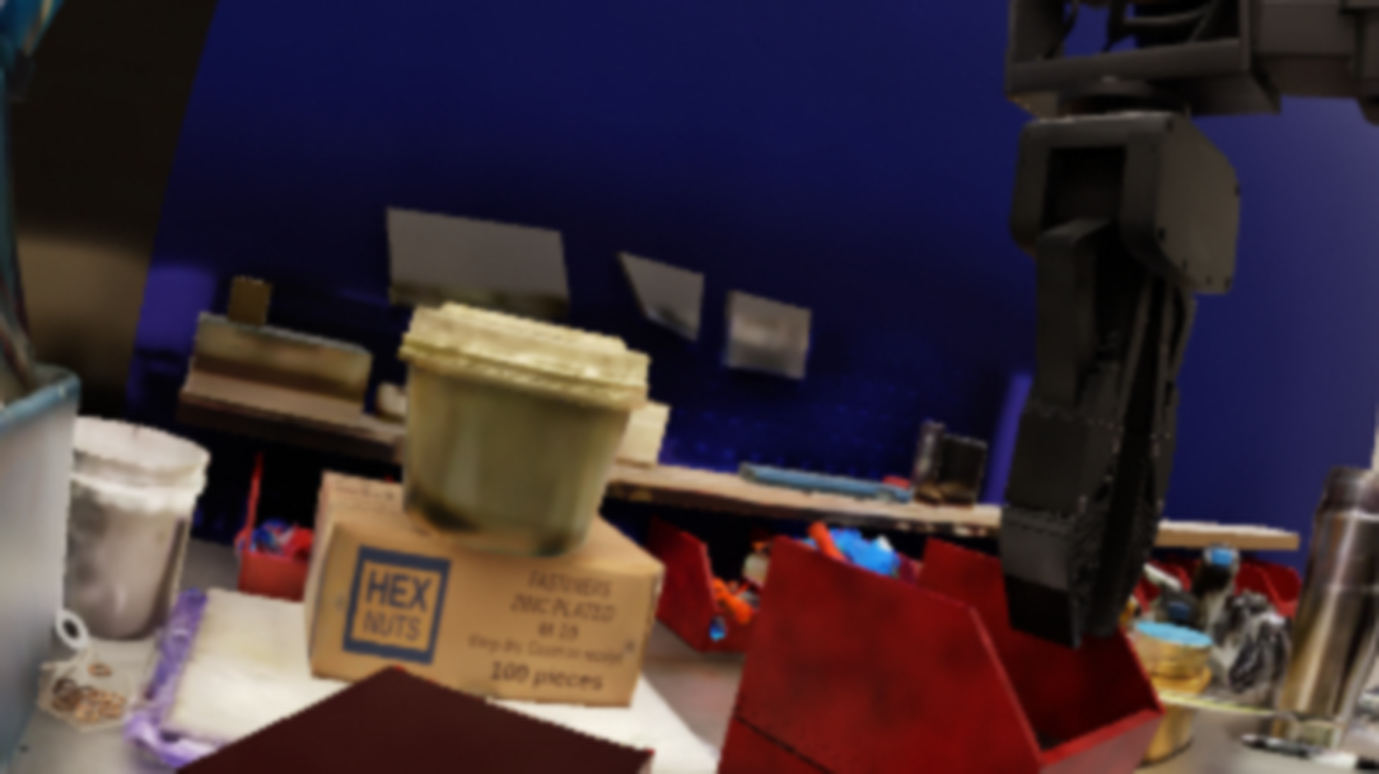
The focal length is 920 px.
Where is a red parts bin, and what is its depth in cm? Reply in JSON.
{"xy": [904, 709], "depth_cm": 26.4}
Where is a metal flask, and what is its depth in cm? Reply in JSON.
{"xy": [1349, 632], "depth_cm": 48.8}
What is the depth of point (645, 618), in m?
0.459
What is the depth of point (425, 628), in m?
0.421
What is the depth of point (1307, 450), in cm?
113.6
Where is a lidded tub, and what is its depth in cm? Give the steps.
Pixel: (519, 488)
Edges: (406, 441), (607, 483)
Apparent span = √((607 − 406)² + (483 − 441)²) = 205 px
Physical span ≈ 10.0 cm
Distance from the camera = focal length × physical span / apparent span = 920 × 10.0 / 205 = 44.9 cm
